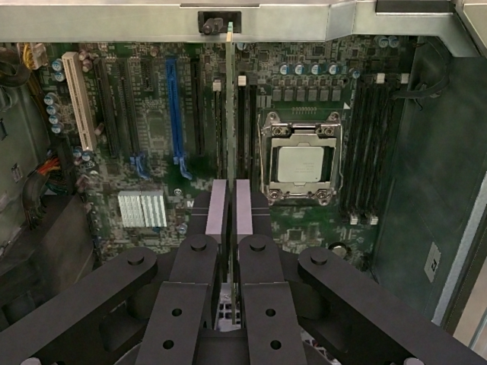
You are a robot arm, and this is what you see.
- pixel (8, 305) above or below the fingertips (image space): below
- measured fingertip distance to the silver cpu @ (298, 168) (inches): 9
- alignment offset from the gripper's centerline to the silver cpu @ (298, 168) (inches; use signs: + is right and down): [2, 4]
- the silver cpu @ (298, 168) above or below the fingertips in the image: above
